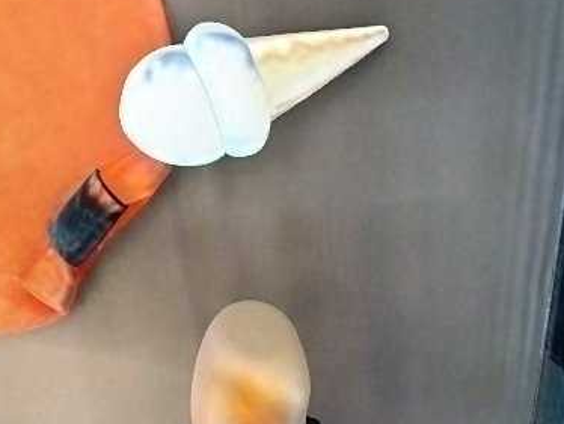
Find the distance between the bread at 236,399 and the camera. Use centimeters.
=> 9.6 centimeters
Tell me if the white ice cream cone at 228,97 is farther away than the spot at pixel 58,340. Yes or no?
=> no
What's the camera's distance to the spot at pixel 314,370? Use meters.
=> 0.184 meters
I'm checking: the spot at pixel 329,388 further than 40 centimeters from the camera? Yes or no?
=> no
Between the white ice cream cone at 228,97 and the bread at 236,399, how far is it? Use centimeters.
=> 7.8 centimeters
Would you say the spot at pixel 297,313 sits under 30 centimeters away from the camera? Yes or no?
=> yes
